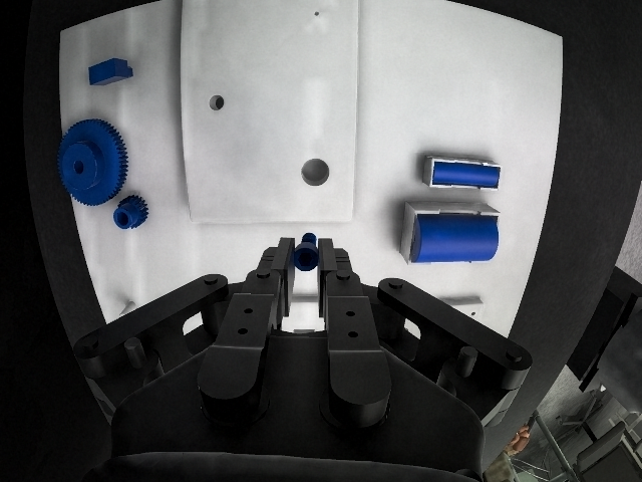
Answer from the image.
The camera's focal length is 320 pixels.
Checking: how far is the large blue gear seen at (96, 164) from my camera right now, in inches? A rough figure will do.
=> 7
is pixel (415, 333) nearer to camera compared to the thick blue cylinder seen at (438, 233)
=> No.
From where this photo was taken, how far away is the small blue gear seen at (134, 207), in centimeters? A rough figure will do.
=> 19
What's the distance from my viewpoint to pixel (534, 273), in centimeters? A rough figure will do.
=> 25
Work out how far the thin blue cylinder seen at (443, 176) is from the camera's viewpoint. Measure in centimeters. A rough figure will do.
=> 19
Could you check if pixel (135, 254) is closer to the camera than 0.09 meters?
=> No.
